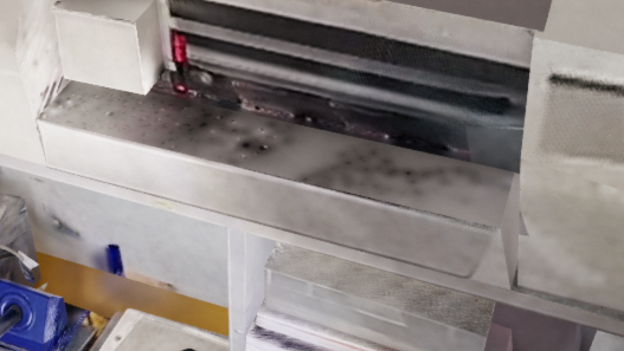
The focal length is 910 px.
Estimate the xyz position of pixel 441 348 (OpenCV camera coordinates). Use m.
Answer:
(0.093, 0.124, 0.661)

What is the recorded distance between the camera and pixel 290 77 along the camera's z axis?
0.599 metres

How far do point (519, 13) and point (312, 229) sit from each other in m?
0.193

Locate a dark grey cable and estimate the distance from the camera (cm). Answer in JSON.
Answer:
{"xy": [1, 324], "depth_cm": 84.8}

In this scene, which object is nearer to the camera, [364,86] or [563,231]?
[563,231]

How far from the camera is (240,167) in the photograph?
0.589 metres

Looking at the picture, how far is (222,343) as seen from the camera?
91.2 centimetres

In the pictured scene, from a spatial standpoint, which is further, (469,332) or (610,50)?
(469,332)

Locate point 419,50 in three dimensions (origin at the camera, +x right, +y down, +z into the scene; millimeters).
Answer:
(65, -76, 554)

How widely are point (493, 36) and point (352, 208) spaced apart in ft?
0.455

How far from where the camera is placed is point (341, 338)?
68.6 centimetres

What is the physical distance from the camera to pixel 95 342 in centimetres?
92.1

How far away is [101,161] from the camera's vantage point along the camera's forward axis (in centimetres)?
62.9

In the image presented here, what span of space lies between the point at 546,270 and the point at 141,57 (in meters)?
0.290

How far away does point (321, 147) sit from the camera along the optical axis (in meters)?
0.606

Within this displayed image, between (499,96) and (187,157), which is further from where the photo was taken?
(187,157)

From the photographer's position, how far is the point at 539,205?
0.532 m

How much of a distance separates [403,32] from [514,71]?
0.070 metres
